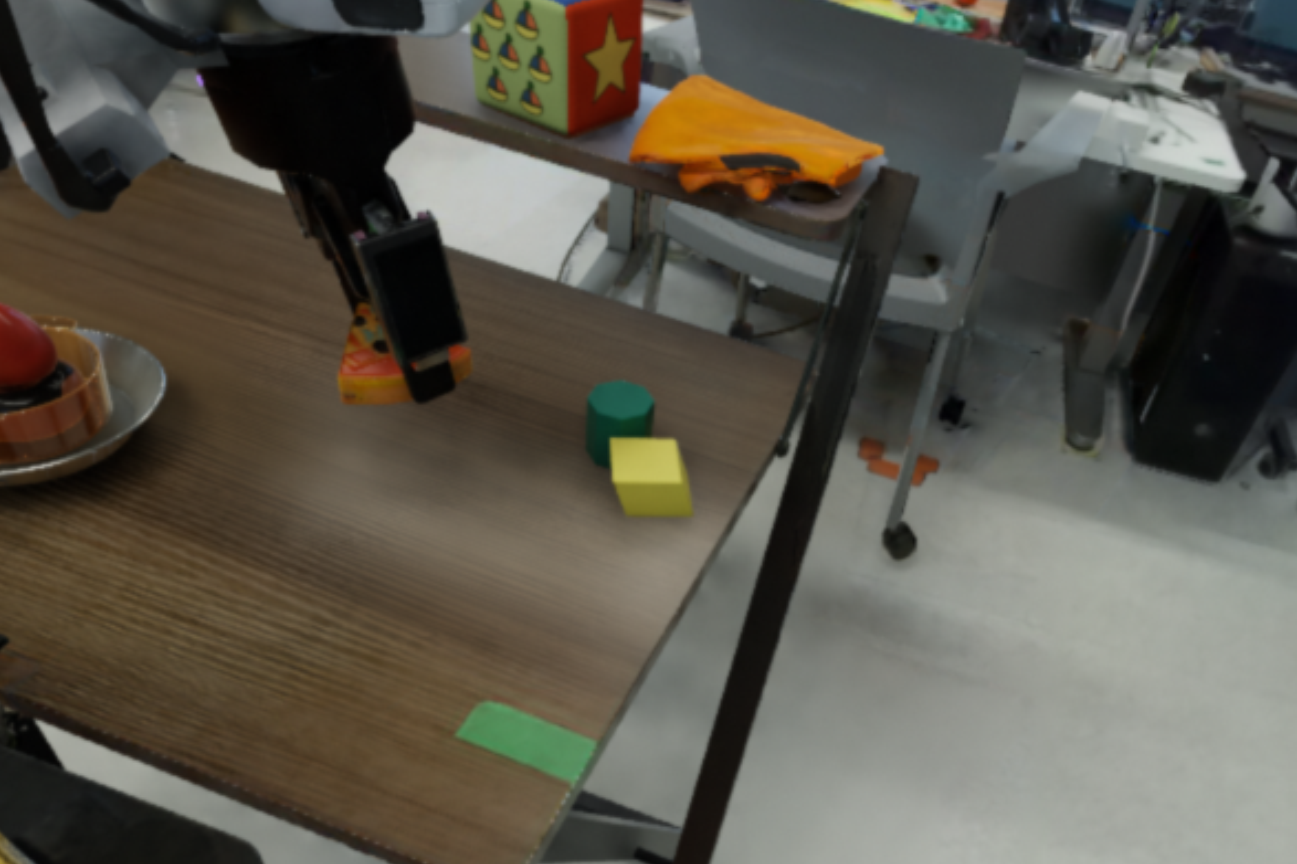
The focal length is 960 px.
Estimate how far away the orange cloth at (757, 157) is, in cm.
62.7
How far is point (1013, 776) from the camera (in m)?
1.339
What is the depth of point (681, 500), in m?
0.554
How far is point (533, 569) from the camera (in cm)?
51.4
